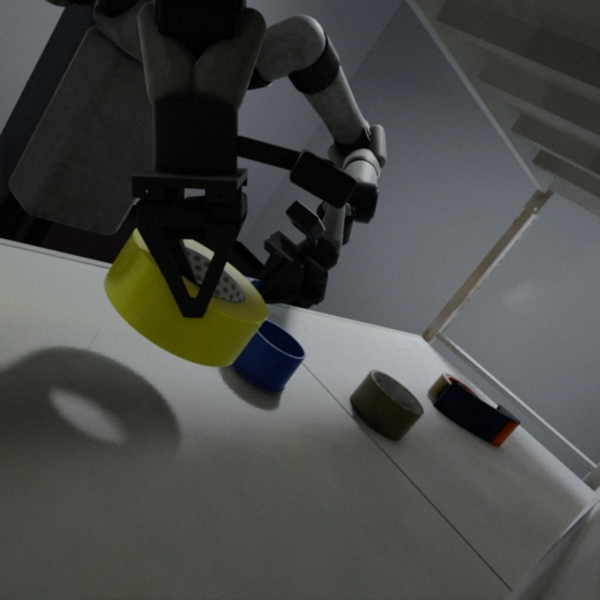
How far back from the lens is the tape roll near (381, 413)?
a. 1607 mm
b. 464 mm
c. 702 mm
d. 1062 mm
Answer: c
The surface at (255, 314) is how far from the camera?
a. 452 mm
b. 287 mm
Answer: a
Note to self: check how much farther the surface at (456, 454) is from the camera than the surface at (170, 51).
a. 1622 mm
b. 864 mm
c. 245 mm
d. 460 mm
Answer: d
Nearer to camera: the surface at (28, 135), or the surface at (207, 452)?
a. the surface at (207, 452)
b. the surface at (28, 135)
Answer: a
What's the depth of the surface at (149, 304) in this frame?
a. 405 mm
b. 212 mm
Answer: a
